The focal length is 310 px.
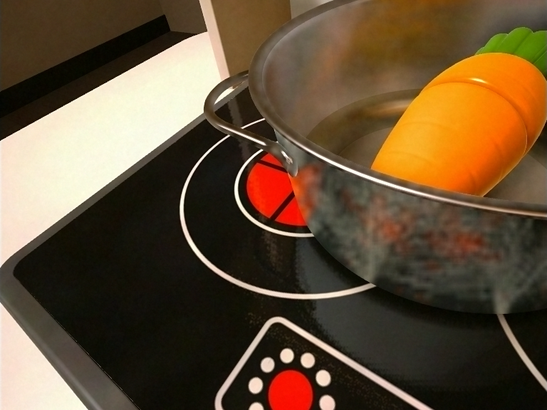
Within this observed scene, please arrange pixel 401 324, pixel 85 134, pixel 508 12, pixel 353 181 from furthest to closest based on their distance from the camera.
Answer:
pixel 85 134
pixel 508 12
pixel 401 324
pixel 353 181

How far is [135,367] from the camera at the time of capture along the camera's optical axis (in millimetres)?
87

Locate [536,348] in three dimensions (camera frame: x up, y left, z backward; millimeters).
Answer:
(-35, -64, -77)

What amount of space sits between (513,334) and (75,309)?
0.128m

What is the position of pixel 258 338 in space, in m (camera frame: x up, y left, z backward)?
(-0.037, 0.004, -0.088)

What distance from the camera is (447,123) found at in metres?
0.084

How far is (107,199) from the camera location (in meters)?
0.139

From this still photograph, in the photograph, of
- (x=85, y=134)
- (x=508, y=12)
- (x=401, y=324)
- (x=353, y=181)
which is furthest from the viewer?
(x=85, y=134)

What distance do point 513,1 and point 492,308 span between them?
0.359 ft

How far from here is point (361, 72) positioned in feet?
0.443

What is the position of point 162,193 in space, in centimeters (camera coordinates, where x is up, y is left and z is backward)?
(0.5, 4.8, -13.6)

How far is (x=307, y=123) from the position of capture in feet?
0.418

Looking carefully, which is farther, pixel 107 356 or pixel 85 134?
pixel 85 134

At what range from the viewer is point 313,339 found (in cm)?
8.5

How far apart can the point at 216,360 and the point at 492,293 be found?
0.229 feet

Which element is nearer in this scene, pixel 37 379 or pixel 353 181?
pixel 353 181

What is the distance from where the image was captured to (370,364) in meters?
0.079

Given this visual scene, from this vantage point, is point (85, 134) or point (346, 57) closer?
point (346, 57)

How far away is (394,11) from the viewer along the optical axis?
0.405 feet

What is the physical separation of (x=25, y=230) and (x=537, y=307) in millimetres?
183

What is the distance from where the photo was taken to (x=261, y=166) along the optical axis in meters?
0.139

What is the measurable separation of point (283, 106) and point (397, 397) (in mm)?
90

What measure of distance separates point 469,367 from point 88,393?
98mm
